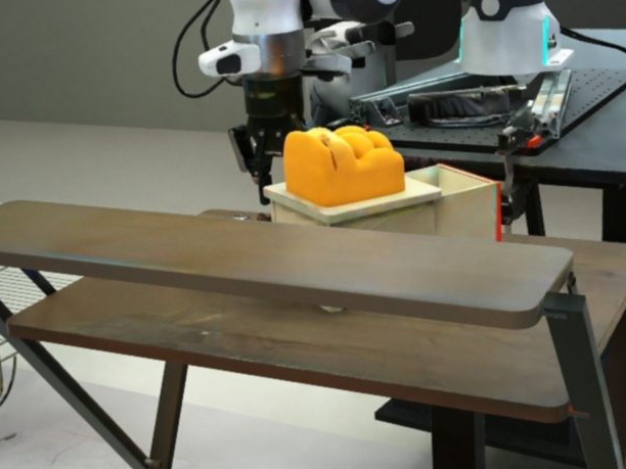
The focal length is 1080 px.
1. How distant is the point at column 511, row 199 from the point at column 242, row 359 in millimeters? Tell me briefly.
I get 535 millimetres.
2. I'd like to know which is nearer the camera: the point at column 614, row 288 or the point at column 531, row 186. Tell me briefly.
the point at column 614, row 288
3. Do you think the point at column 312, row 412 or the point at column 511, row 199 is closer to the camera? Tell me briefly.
The point at column 511, row 199 is closest.
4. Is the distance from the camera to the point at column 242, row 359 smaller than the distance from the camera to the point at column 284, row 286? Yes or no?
No.
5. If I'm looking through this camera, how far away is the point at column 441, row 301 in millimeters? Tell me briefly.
Roughly 834 millimetres.
